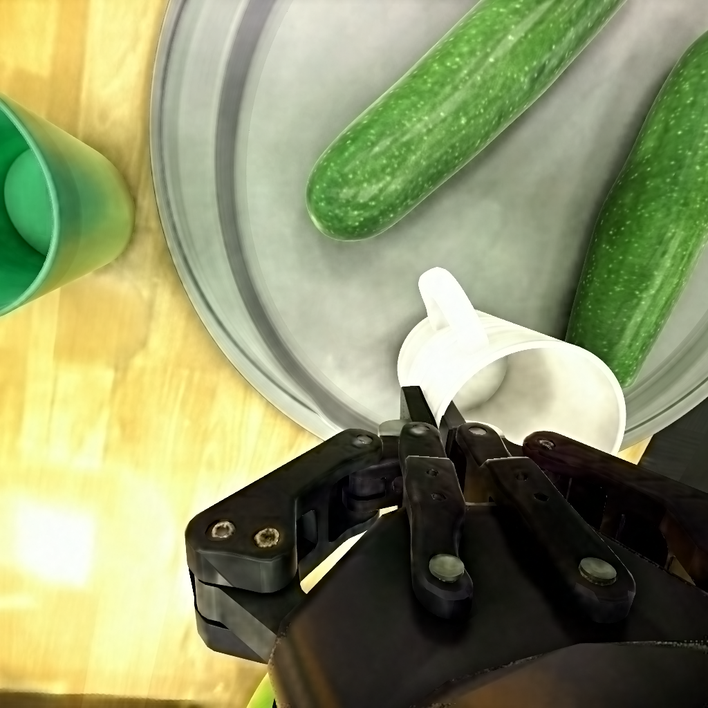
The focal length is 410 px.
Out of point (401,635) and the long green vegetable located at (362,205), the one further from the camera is the long green vegetable located at (362,205).
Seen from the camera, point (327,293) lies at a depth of 216 millimeters.
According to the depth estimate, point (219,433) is 235 millimeters from the camera.
